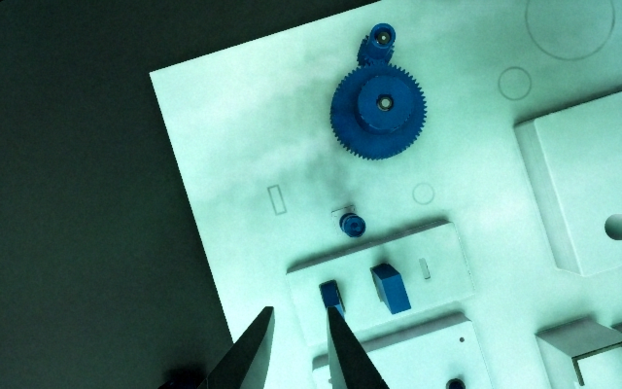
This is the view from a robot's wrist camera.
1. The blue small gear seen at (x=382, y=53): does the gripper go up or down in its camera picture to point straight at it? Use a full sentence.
Seen from the hand camera, aiming at the blue small gear seen at (x=382, y=53) calls for a shift up.
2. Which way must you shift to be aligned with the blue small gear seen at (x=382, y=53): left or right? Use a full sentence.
The blue small gear seen at (x=382, y=53) is positioned to the gripper's right.
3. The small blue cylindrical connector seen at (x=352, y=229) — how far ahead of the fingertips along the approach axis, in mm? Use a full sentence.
In the pointing direction, the distance still to close between the jaws and the small blue cylindrical connector seen at (x=352, y=229) is 29mm.
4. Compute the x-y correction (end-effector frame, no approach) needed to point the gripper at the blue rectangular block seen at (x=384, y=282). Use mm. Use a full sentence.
The lateral and vertical move bringing the gripper in line with the blue rectangular block seen at (x=384, y=282) is 47mm to the right and 0mm up.
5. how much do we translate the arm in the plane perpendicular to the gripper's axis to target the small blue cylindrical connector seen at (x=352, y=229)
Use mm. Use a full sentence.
For the TCP to aim directly at the small blue cylindrical connector seen at (x=352, y=229), the required in-plane correction is 28mm to the right and 30mm up.
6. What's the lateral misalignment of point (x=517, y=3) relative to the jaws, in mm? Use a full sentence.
To line the gripper up with point (x=517, y=3), it needs to move 150mm to the right.
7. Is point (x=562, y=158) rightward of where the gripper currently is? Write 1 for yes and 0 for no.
1
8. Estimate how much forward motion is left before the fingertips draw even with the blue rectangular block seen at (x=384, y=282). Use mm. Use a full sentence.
Along the tool axis, the blue rectangular block seen at (x=384, y=282) sits beyond the tool tip by 22mm.
